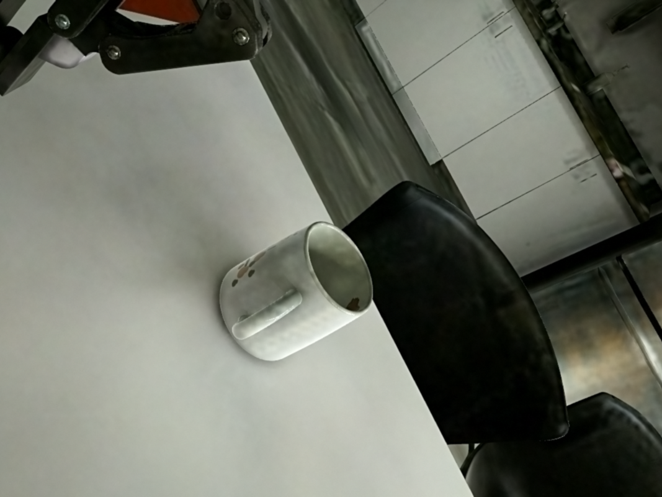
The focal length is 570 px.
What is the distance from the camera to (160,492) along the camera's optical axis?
1.261ft

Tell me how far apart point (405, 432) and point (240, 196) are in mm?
316

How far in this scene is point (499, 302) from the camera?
3.108ft

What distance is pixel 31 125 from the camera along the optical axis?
0.436 meters

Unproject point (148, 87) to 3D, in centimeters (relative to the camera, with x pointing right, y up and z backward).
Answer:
(-17.9, 15.8, -56.3)

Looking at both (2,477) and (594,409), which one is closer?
(2,477)

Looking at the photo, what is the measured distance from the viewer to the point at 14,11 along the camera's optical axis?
0.724ft

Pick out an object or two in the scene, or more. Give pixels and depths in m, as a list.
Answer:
- white mug (274, 320): 0.424 m

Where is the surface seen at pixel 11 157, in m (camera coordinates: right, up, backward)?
(-0.230, 0.065, -0.410)

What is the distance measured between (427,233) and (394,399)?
1.126ft

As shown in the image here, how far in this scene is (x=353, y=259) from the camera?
20.50 inches

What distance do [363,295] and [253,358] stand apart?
0.370 ft

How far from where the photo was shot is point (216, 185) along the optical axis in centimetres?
57.6

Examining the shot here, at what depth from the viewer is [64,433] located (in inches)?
13.89

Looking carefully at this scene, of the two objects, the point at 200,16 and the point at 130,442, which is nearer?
the point at 200,16

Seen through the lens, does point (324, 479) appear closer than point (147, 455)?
No

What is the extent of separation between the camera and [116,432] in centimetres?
37.9

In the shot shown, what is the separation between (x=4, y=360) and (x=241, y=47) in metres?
0.260
